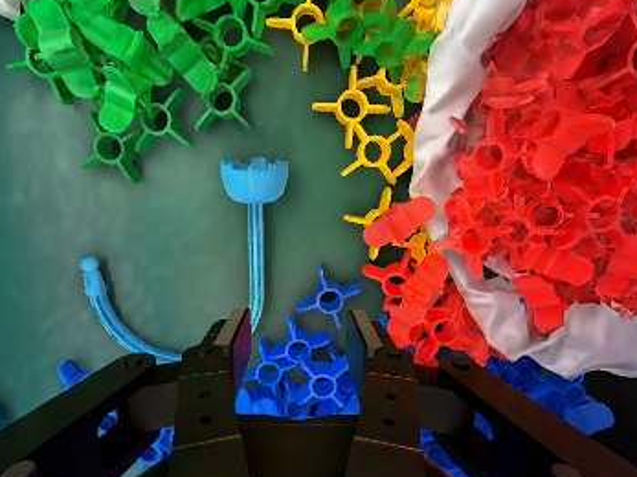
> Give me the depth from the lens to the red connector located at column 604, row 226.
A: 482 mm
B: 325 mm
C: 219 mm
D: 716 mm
C
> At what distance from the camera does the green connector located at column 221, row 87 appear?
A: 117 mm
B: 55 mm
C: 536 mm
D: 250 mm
D
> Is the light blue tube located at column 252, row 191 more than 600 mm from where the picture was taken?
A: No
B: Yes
A
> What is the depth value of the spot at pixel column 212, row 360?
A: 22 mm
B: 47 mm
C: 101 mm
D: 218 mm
C
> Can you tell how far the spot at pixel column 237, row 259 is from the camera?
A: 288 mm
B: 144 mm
A
